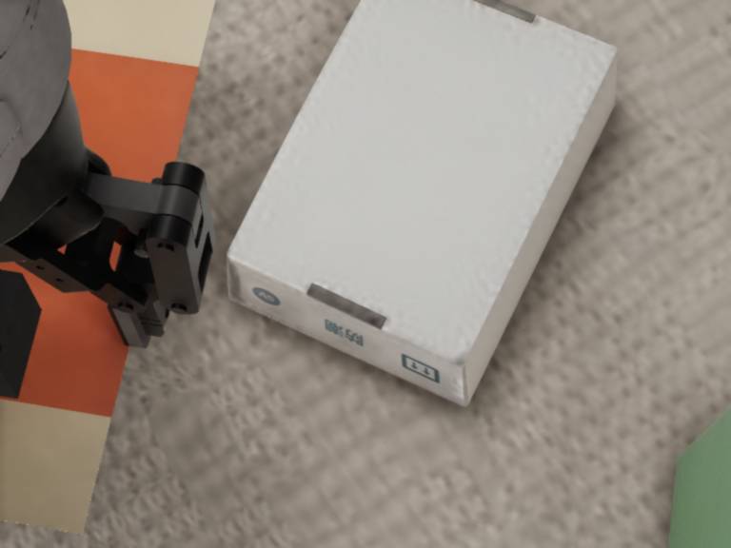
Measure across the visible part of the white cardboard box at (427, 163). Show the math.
Physical size ≈ 13.6 cm
Endpoints: (337, 349), (506, 3)
Size in the image = sqrt((506 - 337)^2 + (349 - 3)^2) = 385 px
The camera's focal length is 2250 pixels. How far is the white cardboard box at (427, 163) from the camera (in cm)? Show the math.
Distance = focal length * physical size / size in the image = 2250 * 13.6 / 385 = 79.5 cm
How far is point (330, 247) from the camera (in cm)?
76.2
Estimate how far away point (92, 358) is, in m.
0.732
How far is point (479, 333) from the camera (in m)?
0.747
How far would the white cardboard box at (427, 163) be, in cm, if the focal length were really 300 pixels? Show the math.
Distance = focal length * physical size / size in the image = 300 * 13.6 / 385 = 10.6 cm
